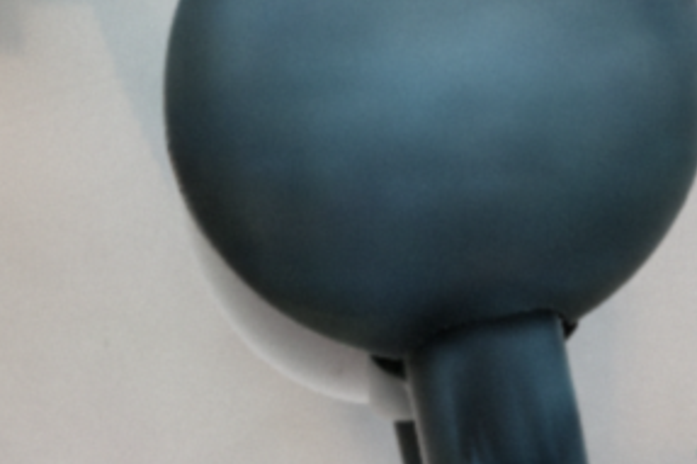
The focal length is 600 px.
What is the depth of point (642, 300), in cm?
33.2
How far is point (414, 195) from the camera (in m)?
0.105
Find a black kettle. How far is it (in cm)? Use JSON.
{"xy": [363, 120], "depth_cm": 10.5}
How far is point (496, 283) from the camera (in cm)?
10.9
